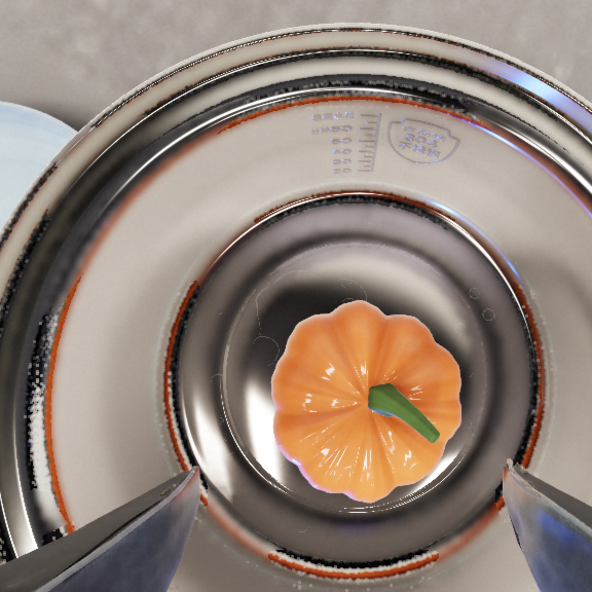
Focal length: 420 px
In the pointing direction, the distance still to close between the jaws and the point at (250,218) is 10.8 cm.
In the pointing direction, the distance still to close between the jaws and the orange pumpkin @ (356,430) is 3.0 cm.
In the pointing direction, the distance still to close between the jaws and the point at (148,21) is 20.3 cm.
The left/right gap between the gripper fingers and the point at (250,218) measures 5.0 cm left.
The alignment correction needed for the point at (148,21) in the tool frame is 13.5 cm left and 21.9 cm up.
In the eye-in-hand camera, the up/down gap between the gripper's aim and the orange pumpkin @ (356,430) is 0.2 cm up.
